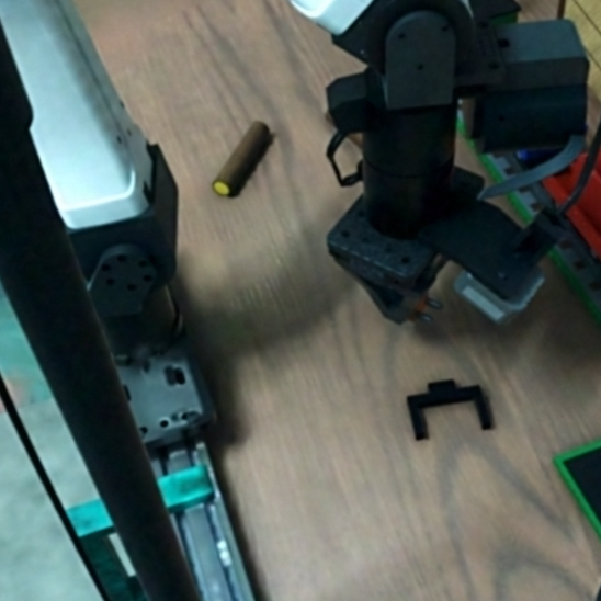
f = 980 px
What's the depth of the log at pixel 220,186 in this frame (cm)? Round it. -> Roughly 87 centimeters
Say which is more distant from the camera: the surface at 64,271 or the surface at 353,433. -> The surface at 353,433
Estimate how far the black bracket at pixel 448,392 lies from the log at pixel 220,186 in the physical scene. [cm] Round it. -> Roughly 29 centimeters
